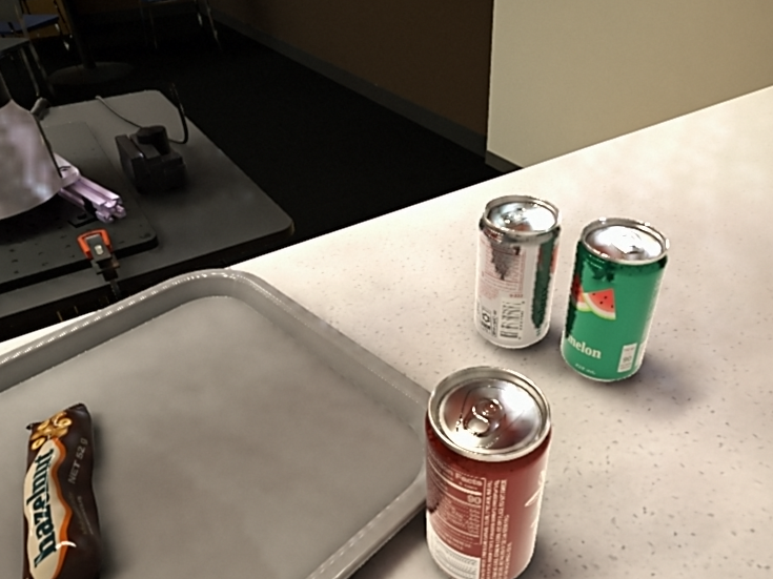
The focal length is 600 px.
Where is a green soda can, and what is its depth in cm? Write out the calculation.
Location: (621, 249)
Opposite edges: (589, 378), (631, 219)
Span in pixels = sqrt((631 - 589)^2 + (378 - 219)^2) = 164 px
Physical span: about 11.2 cm
Depth = focal length * physical span / span in pixels = 600 * 11.2 / 164 = 41.0 cm
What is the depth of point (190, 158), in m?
0.886
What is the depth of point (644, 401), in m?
0.409
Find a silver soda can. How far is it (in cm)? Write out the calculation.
Location: (514, 313)
Opposite edges: (512, 347), (522, 194)
Span in pixels = sqrt((522 - 512)^2 + (347 - 194)^2) = 153 px
Physical span: about 11.3 cm
Depth = focal length * physical span / span in pixels = 600 * 11.3 / 153 = 44.3 cm
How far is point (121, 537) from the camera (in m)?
0.327
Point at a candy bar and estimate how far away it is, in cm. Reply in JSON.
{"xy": [48, 509], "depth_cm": 31.5}
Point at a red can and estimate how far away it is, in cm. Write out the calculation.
Location: (509, 417)
Opposite edges: (426, 476), (544, 476)
Span in pixels = 544 - 426 = 118 px
Physical span: about 5.4 cm
Depth = focal length * physical span / span in pixels = 600 * 5.4 / 118 = 27.5 cm
